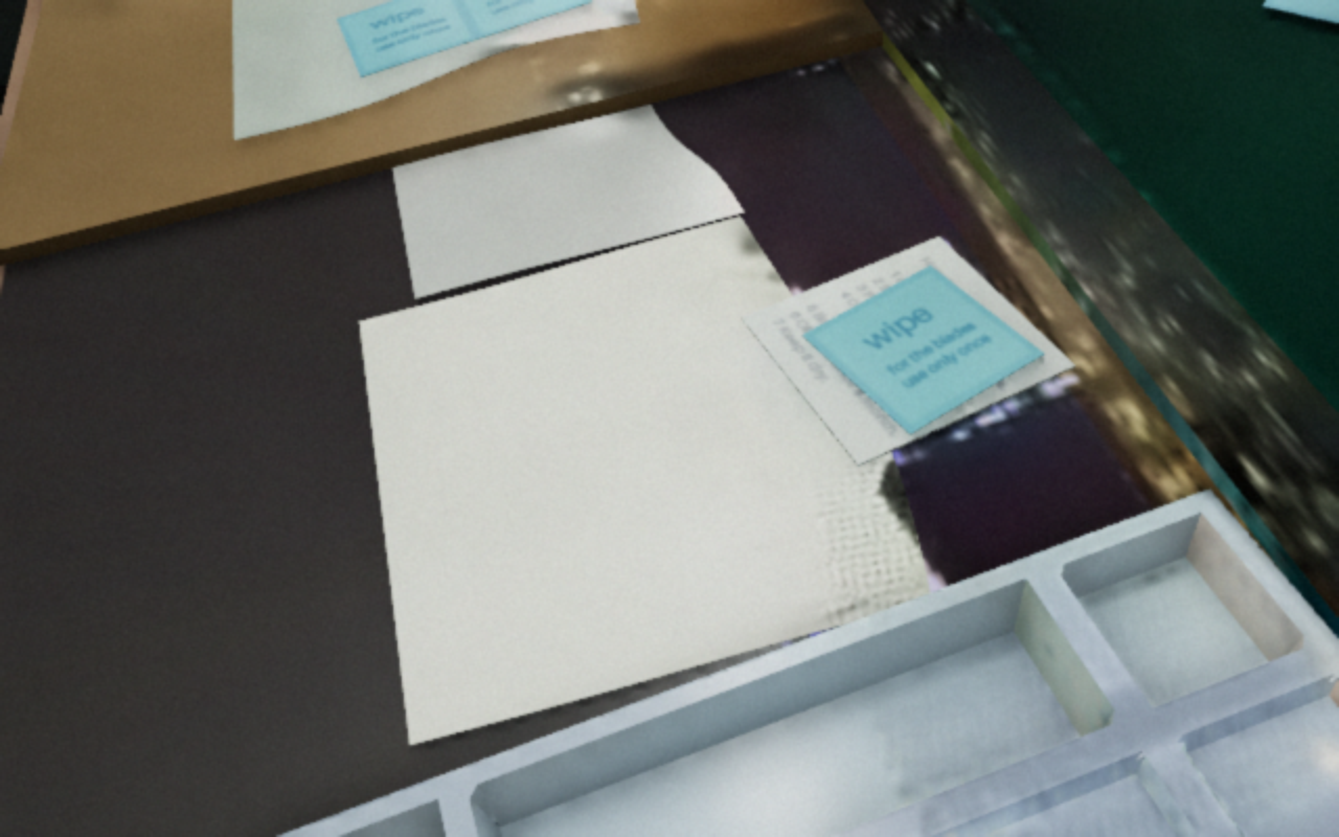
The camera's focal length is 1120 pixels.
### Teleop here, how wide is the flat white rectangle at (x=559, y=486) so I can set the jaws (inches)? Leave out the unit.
5.2

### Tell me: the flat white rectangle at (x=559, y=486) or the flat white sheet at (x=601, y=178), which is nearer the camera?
flat white rectangle

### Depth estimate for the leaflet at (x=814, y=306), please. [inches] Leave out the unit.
14.4

